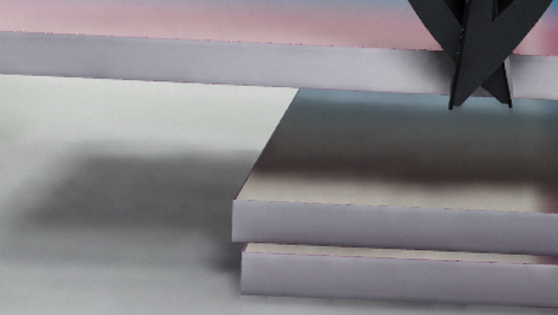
Camera-to-spot at pixel (x=281, y=272) range? A rough figure will do. 47cm.
The spot at pixel (x=371, y=189) — depth? A rough figure will do. 50cm.
Estimate the real-world distance between the spot at pixel (x=515, y=175) and the spot at pixel (x=366, y=75). A rough figure will do. 6cm.
What's the as-the-crow-flies distance from the spot at pixel (x=547, y=168) to the spot at pixel (x=323, y=211)? A rough figure will do. 7cm.
Q: distance between the spot at pixel (x=281, y=272) and the spot at pixel (x=557, y=200)? A rough figure will do. 5cm.
Does the gap between the lens and the spot at pixel (x=547, y=168) exceed 29cm? True or false? True.
